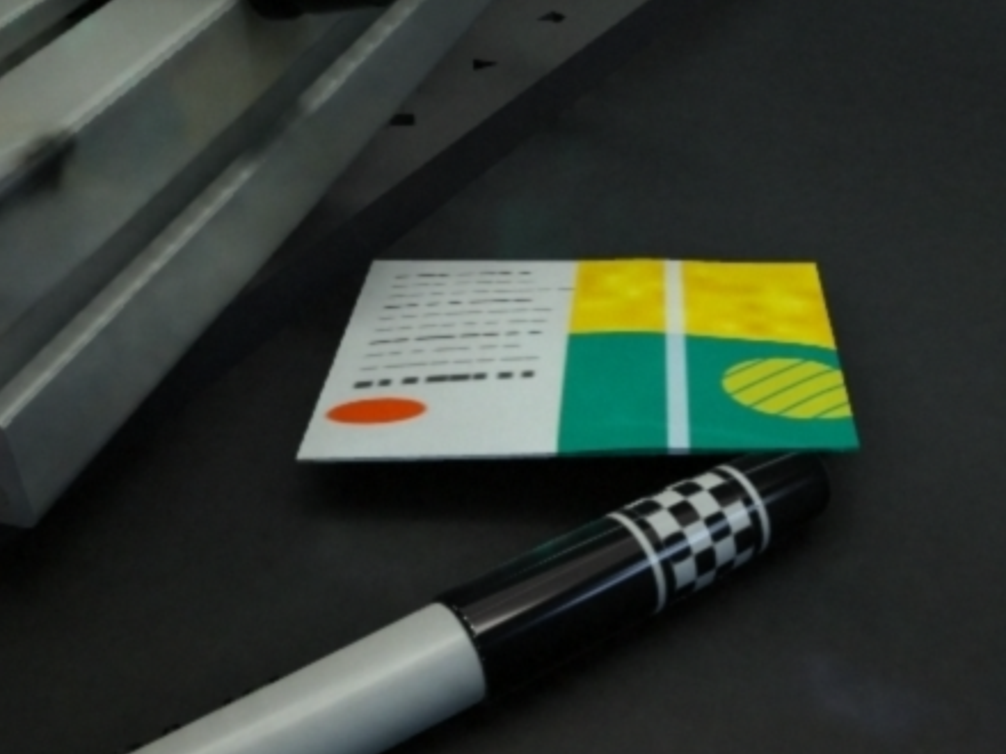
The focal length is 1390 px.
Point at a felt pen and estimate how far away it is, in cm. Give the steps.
Position in the image: (277, 739)
Endpoints: (347, 646), (394, 744)
Apparent size = sqrt((394 - 347)^2 + (744 - 646)^2) = 109 px
Physical size: about 1.1 cm
Distance = focal length * physical size / apparent size = 1390 * 1.1 / 109 = 14.0 cm
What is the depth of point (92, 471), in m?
0.182
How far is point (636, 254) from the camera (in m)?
0.227
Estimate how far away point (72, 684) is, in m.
0.155
